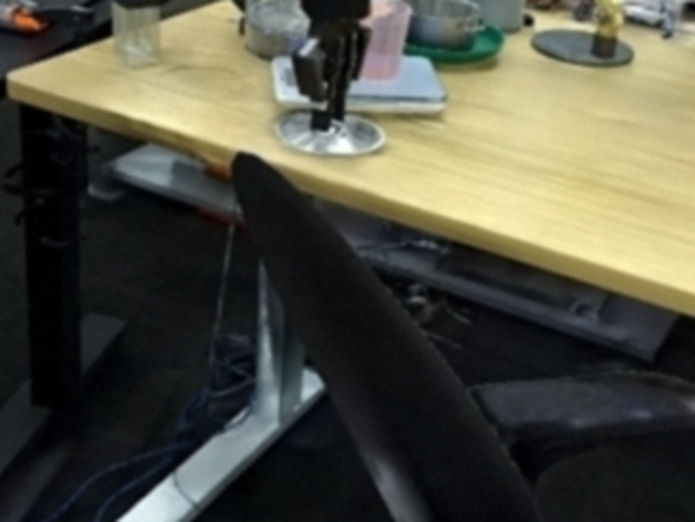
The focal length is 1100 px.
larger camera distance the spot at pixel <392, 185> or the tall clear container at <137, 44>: The tall clear container at <137, 44>.
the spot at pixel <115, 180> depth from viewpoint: 2.91 m.
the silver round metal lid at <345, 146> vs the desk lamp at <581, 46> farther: The desk lamp.
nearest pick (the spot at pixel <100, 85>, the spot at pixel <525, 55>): The spot at pixel <100, 85>.
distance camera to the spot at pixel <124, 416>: 2.03 m.
